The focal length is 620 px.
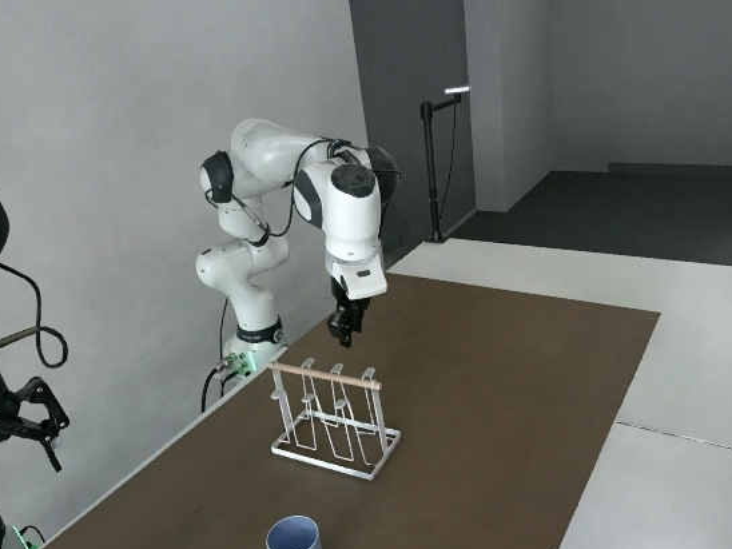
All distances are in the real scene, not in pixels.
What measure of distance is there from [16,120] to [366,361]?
1.058 meters

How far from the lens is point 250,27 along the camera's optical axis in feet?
7.091

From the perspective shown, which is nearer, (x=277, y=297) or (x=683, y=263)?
(x=683, y=263)

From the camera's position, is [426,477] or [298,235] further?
[298,235]

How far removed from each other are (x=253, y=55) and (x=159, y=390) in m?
1.196

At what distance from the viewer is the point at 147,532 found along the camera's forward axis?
110.0cm

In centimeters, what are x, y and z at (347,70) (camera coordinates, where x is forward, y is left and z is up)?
(266.1, 7.8, 87.1)

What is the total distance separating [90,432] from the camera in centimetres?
182.9

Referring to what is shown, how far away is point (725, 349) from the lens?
138.4 centimetres

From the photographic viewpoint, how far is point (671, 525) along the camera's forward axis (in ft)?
3.201

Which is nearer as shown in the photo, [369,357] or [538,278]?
[369,357]

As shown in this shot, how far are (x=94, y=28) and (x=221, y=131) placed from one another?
52.5 cm

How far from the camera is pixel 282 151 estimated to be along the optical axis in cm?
116.2

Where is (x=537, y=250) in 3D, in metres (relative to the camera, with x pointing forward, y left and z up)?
(2.004, -0.548, 0.077)

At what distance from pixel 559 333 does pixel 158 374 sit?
49.58 inches

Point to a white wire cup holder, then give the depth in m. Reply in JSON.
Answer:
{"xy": [349, 380], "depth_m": 1.138}

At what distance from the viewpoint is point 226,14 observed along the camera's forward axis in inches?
81.26

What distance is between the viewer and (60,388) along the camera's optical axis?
173.2 cm
